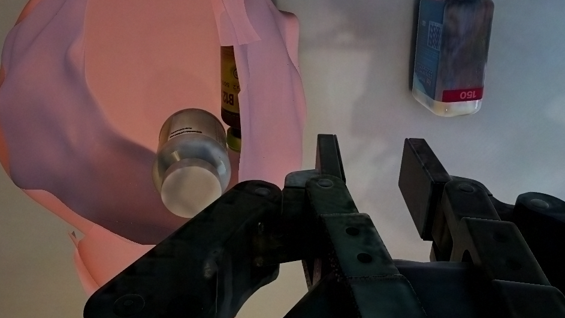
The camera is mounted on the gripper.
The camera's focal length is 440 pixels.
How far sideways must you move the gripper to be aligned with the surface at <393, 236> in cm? 7.5 centimetres to the right.
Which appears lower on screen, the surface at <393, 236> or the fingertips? The surface at <393, 236>.
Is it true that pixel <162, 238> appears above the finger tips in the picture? No.
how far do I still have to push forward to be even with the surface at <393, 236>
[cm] Roughly 23.3 centimetres.
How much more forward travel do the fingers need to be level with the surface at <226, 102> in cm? Roughly 16.2 centimetres.
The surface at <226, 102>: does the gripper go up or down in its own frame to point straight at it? Down.
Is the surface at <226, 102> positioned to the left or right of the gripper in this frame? Left.
